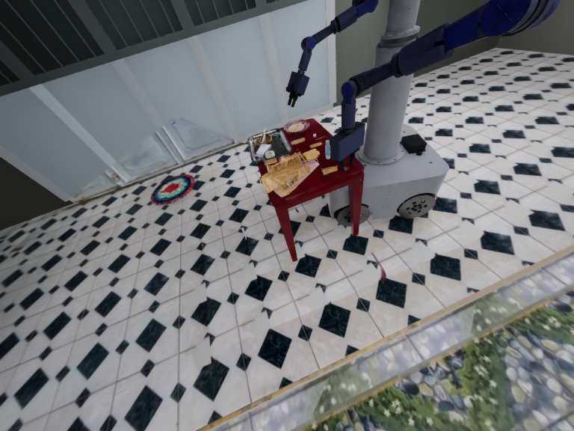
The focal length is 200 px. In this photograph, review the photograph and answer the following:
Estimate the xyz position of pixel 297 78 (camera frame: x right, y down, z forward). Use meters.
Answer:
(0.054, -0.725, 1.070)

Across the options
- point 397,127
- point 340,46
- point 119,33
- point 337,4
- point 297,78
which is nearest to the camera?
point 397,127

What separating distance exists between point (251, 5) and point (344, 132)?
1708 mm

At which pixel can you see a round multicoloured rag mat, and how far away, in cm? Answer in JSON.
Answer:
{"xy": [184, 183], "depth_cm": 194.2}

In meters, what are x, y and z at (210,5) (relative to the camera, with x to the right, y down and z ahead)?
(-0.585, -1.601, 1.537)

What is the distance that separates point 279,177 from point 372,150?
1.838ft

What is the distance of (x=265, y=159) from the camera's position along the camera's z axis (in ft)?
3.292

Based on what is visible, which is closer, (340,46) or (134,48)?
(134,48)

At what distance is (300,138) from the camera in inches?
43.50

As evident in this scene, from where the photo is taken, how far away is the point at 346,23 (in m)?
1.001

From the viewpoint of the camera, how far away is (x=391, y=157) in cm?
109.0

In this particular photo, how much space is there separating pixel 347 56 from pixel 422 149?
164.9 centimetres

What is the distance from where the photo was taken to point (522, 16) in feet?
1.091

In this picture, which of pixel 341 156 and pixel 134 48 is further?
pixel 134 48

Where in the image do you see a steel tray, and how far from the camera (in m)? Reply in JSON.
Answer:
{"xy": [273, 135], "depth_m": 1.191}

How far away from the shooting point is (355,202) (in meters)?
0.988

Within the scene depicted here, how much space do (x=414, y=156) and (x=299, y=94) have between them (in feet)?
2.316

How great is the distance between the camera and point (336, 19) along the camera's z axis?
100.5cm

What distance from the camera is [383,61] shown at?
805mm

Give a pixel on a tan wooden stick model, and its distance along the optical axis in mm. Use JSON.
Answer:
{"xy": [287, 174], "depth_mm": 893}
